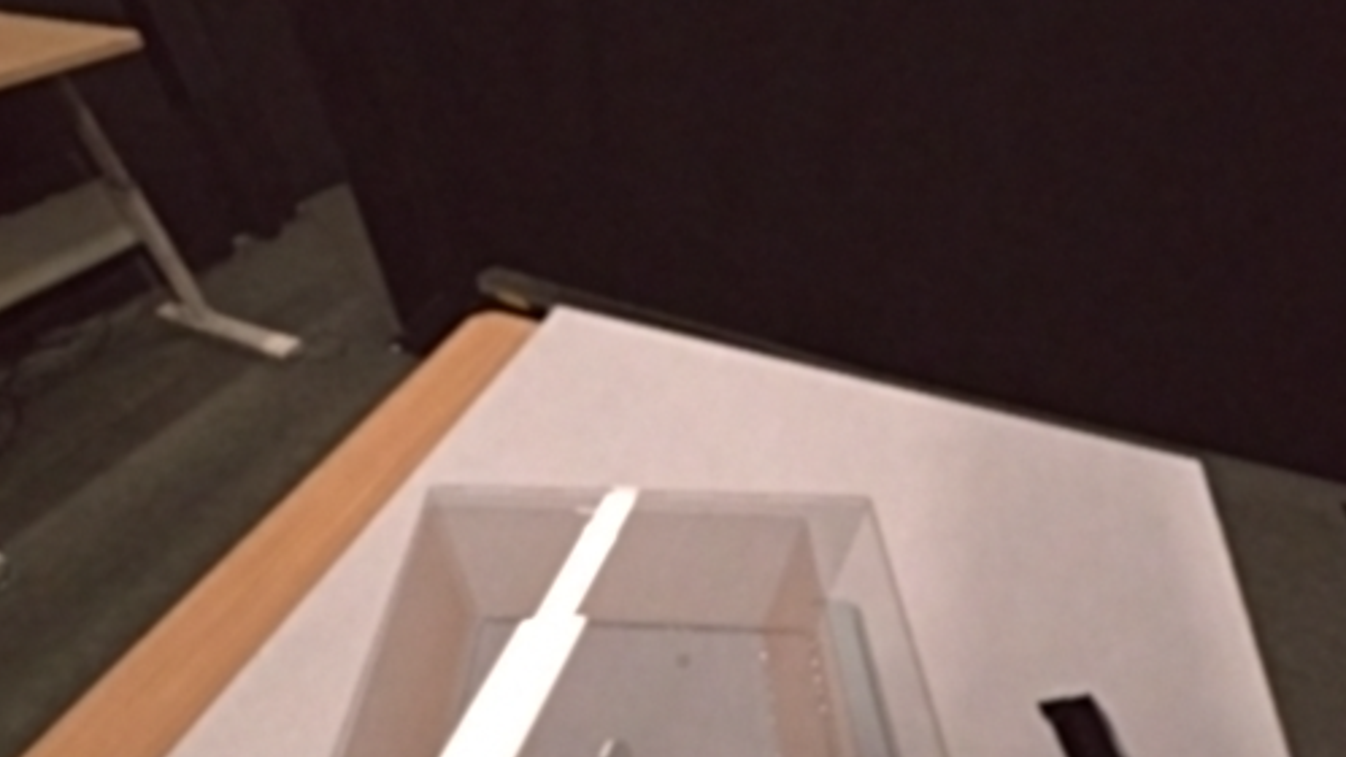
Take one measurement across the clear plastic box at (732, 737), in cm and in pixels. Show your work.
True size ≈ 19.1 cm
Edge pixels: (341, 728), (945, 743)
Apparent size = √((945 − 341)² + (743 − 728)²) = 604 px
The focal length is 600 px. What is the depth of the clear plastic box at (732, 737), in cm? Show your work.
Distance = focal length × true size / apparent size = 600 × 19.1 / 604 = 19.0 cm
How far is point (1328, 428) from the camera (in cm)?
117.3
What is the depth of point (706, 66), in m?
1.210
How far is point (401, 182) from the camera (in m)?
1.537
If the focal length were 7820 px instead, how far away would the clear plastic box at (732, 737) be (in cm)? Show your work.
Distance = focal length × true size / apparent size = 7820 × 19.1 / 604 = 247.3 cm
